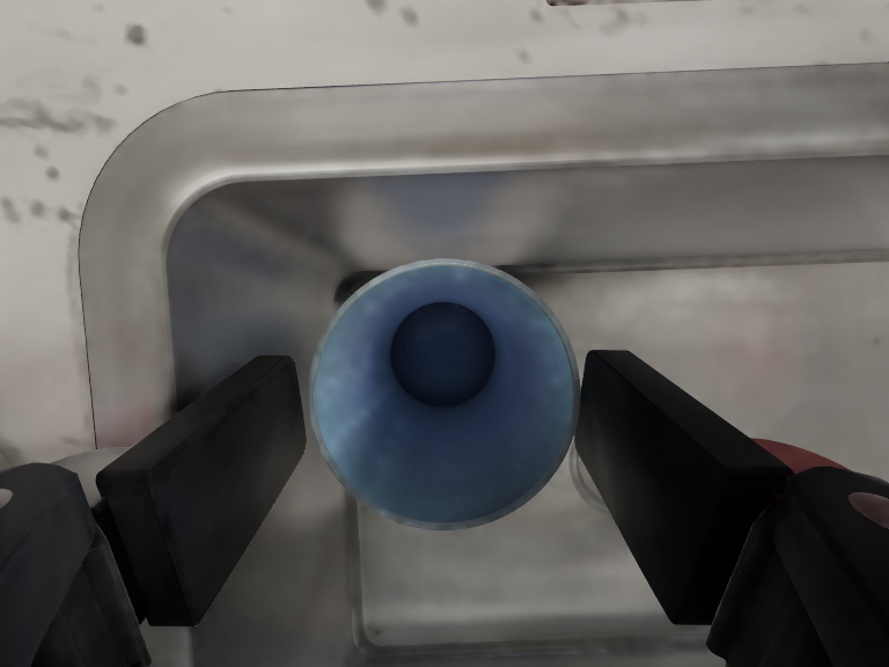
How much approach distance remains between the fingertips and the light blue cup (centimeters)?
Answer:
Approximately 1.1 centimeters
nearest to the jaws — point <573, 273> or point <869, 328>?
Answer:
Point <573, 273>
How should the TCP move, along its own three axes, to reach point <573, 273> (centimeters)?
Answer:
Right 4.6 centimeters, up 1.8 centimeters and forward 5.7 centimeters
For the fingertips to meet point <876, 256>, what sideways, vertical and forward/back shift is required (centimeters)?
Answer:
Right 15.1 centimeters, up 2.4 centimeters and forward 5.7 centimeters
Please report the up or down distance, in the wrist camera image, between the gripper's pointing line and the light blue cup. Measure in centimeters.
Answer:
Down 2.0 centimeters
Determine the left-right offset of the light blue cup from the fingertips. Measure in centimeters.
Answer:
Left 0.3 centimeters
